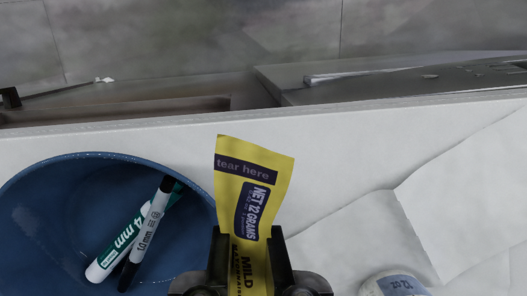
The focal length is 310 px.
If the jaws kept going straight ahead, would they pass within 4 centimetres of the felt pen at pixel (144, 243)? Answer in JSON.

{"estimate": false}

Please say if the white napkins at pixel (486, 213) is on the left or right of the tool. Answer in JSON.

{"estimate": "right"}

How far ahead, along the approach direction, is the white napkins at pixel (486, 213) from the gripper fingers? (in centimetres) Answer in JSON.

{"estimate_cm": 12.0}

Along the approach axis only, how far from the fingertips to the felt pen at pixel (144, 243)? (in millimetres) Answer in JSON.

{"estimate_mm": 85}

